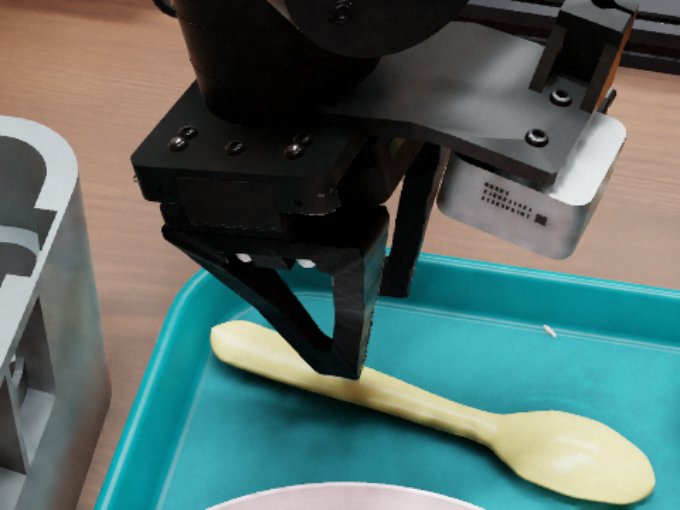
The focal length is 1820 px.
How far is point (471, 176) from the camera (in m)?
0.503
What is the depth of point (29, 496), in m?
0.549
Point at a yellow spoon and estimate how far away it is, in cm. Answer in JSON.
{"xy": [601, 458], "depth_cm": 59.6}
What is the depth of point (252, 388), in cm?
63.5
